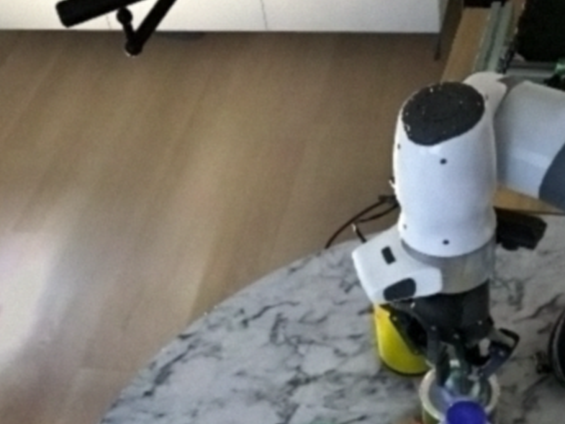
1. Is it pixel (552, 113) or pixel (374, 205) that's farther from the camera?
pixel (374, 205)
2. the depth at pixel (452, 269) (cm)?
84.9 centimeters
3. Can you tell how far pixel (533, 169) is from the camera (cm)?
82.1 centimeters
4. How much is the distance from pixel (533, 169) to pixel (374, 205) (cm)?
166.0 centimeters
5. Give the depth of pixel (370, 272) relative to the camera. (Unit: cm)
87.4 centimeters
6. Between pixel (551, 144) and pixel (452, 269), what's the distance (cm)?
13.7 centimeters
